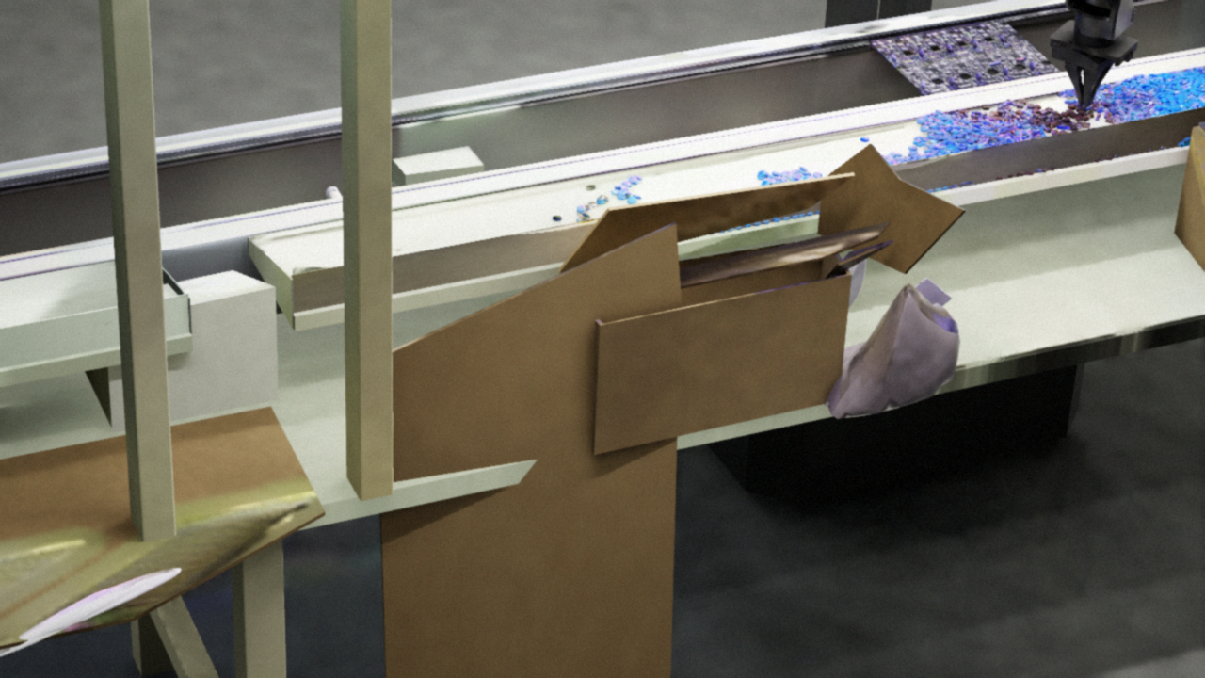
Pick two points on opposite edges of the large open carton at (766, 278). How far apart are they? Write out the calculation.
Physical size ≈ 27.7 cm
Endpoints: (745, 188), (798, 409)
Size in the image = √((798 − 745)² + (409 − 188)²) = 227 px
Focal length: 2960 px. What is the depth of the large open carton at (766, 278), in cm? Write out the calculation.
Distance from the camera = focal length × physical size / size in the image = 2960 × 27.7 / 227 = 361.2 cm
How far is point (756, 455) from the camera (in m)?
4.528
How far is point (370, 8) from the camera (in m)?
3.088
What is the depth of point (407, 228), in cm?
370.7
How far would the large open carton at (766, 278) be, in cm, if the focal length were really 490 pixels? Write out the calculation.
Distance from the camera = focal length × physical size / size in the image = 490 × 27.7 / 227 = 59.8 cm
